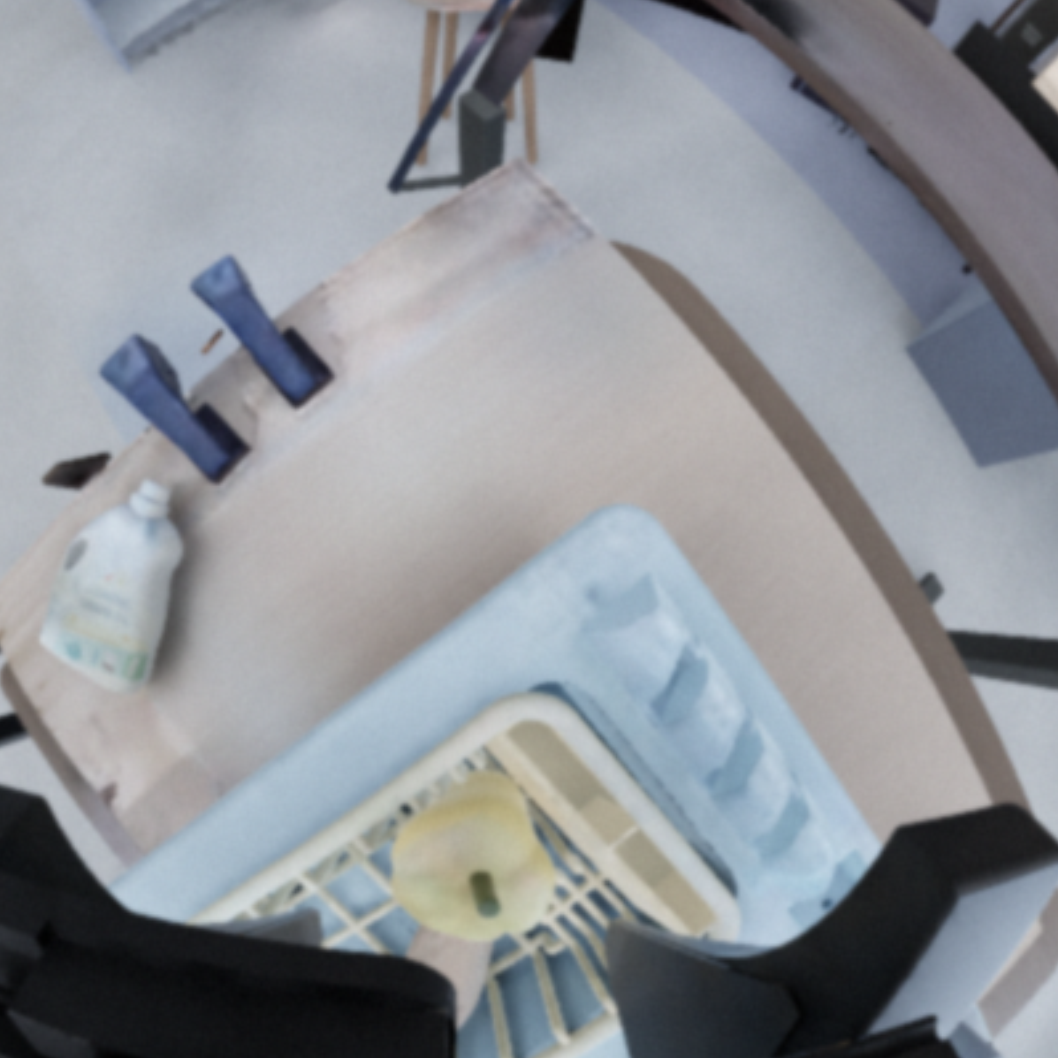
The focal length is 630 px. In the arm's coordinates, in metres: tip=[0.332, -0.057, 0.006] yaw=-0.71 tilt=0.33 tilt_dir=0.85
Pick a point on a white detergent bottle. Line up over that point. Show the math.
White detergent bottle: pixel (104, 571)
Where the gripper would land: (465, 880)
Gap right in the image ≈ -0.165 m
Gap up in the image ≈ 0.085 m
Image right, in the arm's axes = (cos(yaw), sin(yaw)) = (cos(-0.71), sin(-0.71)) = (0.758, -0.652)
Image up, in the arm's axes = (-sin(yaw), cos(yaw)) = (0.652, 0.758)
Move = gap right · image right + gap up · image up = -0.165 · (0.758, -0.652) + 0.085 · (0.652, 0.758) = (-0.070, 0.172) m
New position = tip + move = (0.332, -0.057) + (-0.070, 0.172) = (0.262, 0.115) m
Length of the move = √((-0.070)² + 0.172²) = 0.186 m
Lined up before the move (within 0.02 m)? 0.186 ≥ 0.02, so no
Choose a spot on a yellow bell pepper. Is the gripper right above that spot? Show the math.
Yellow bell pepper: pixel (470, 847)
Where the gripper would land: (465, 880)
Gap right in the image ≈ 0.001 m
Gap up in the image ≈ 0.011 m
Image right, in the arm's axes = (cos(yaw), sin(yaw)) = (cos(-0.71), sin(-0.71)) = (0.758, -0.652)
Image up, in the arm's axes = (-sin(yaw), cos(yaw)) = (0.652, 0.758)
Move = gap right · image right + gap up · image up = 0.001 · (0.758, -0.652) + 0.011 · (0.652, 0.758) = (0.008, 0.008) m
New position = tip + move = (0.332, -0.057) + (0.008, 0.008) = (0.340, -0.049) m
Length of the move = √(0.008² + 0.008²) = 0.011 m
Lined up (within 0.02 m)? 0.011 < 0.02, so yes
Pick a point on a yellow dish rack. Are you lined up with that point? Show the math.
Yellow dish rack: pixel (571, 778)
Where the gripper would land: (465, 880)
Gap right in the image ≈ 0.039 m
Gap up in the image ≈ 0.015 m
Image right, in the arm's axes = (cos(yaw), sin(yaw)) = (cos(-0.71), sin(-0.71)) = (0.758, -0.652)
Image up, in the arm's axes = (-sin(yaw), cos(yaw)) = (0.652, 0.758)
Move = gap right · image right + gap up · image up = 0.039 · (0.758, -0.652) + 0.015 · (0.652, 0.758) = (0.039, -0.014) m
New position = tip + move = (0.332, -0.057) + (0.039, -0.014) = (0.371, -0.071) m
Length of the move = √(0.039² + (-0.014)²) = 0.041 m
Lined up (within 0.02 m)? 0.041 ≥ 0.02, so no
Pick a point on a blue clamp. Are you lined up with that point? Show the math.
Blue clamp: pixel (271, 348)
Where the gripper would land: (465, 880)
Gap right in the image ≈ -0.090 m
Gap up in the image ≈ 0.183 m
Image right, in the arm's axes = (cos(yaw), sin(yaw)) = (cos(-0.71), sin(-0.71)) = (0.758, -0.652)
Image up, in the arm's axes = (-sin(yaw), cos(yaw)) = (0.652, 0.758)
Move = gap right · image right + gap up · image up = -0.090 · (0.758, -0.652) + 0.183 · (0.652, 0.758) = (0.051, 0.197) m
New position = tip + move = (0.332, -0.057) + (0.051, 0.197) = (0.383, 0.140) m
Length of the move = √(0.051² + 0.197²) = 0.203 m
Lined up (within 0.02 m)? 0.203 ≥ 0.02, so no
